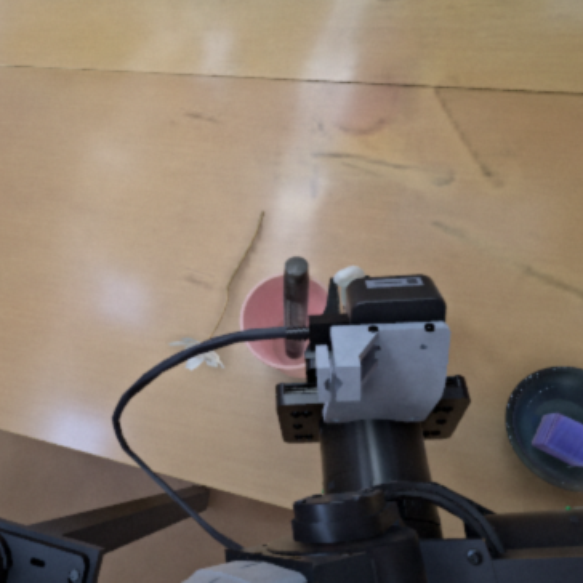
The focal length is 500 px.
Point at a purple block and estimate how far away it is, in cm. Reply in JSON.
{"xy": [550, 433], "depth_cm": 37.4}
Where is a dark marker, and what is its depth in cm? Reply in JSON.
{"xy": [297, 314], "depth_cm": 40.3}
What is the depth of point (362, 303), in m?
0.226
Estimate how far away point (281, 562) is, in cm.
16.6
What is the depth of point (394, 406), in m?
0.248
